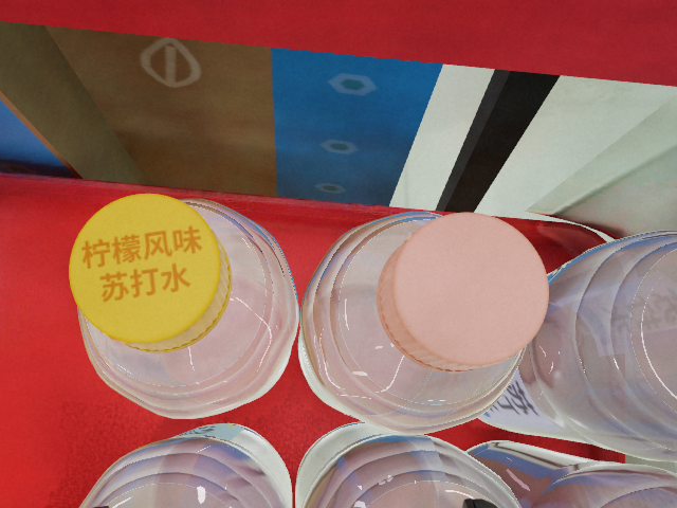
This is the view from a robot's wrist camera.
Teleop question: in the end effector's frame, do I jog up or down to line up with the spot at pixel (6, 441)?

down

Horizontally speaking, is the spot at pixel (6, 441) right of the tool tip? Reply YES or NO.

NO

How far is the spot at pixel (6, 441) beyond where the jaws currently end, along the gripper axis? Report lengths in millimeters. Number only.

185

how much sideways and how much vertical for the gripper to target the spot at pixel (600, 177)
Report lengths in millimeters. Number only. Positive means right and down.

[+119, -3]

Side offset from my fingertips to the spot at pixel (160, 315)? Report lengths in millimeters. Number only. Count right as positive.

-24

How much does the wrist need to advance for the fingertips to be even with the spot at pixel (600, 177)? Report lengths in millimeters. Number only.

180

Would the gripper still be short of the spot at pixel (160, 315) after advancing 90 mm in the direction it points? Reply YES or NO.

NO

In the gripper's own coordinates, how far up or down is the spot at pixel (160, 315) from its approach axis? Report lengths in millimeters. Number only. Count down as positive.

-14

